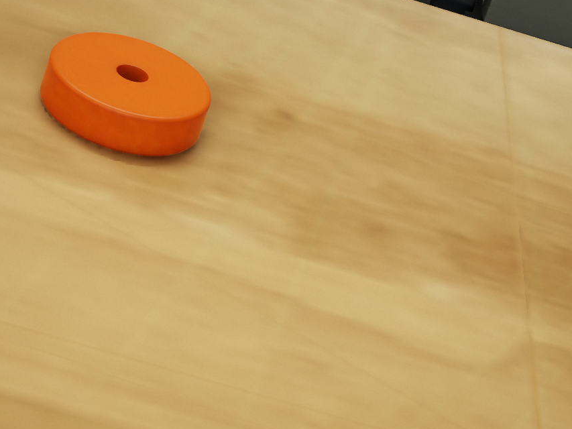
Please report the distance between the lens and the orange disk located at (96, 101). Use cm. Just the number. 54.7
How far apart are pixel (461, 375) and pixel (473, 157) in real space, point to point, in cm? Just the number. 9.7
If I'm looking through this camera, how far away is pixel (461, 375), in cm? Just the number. 51.8
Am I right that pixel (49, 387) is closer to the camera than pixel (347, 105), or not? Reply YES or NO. YES
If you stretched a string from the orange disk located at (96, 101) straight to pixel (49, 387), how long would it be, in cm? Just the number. 9.5
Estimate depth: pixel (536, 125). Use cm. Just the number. 62.9
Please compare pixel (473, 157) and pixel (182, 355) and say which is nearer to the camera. pixel (182, 355)
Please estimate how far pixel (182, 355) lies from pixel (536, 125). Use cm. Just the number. 16.6
